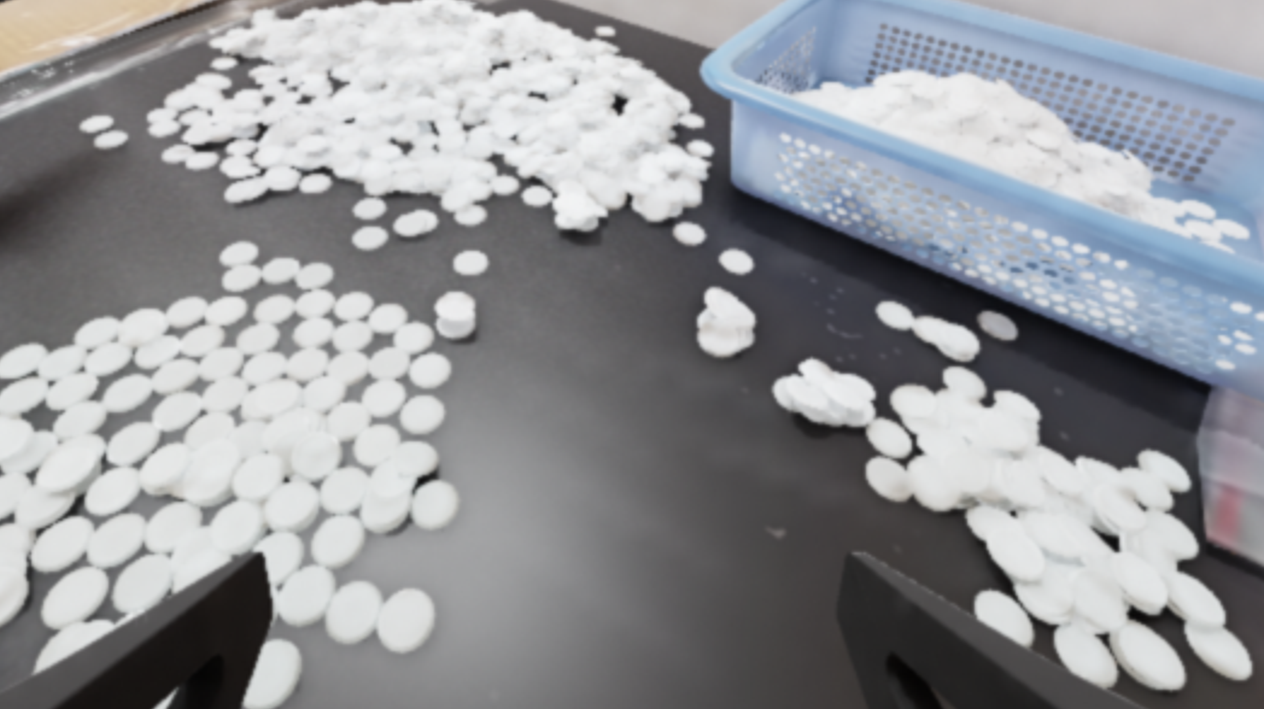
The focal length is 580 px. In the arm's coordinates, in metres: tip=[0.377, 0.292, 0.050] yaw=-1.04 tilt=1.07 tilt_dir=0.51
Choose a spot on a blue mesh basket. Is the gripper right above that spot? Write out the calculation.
Blue mesh basket: at (1253, 191)
Spot straight below the gripper: (541, 673)
Error right in the picture ≈ 0.384 m
Error up in the picture ≈ 0.220 m
Picture right, in the arm's axes = (cos(yaw), sin(yaw)) = (cos(-1.04), sin(-1.04)) = (0.506, -0.862)
Picture up, in the arm's axes = (-sin(yaw), cos(yaw)) = (0.862, 0.506)
Move = error right × picture right + error up × picture up = 0.384 × (0.506, -0.862) + 0.220 × (0.862, 0.506) = (0.384, -0.220) m
Target = tip + move = (0.377, 0.292) + (0.384, -0.220) = (0.761, 0.072) m
Length of the move = √(0.384² + (-0.220)²) = 0.443 m
Lined up (within 0.02 m)? 0.443 ≥ 0.02, so no
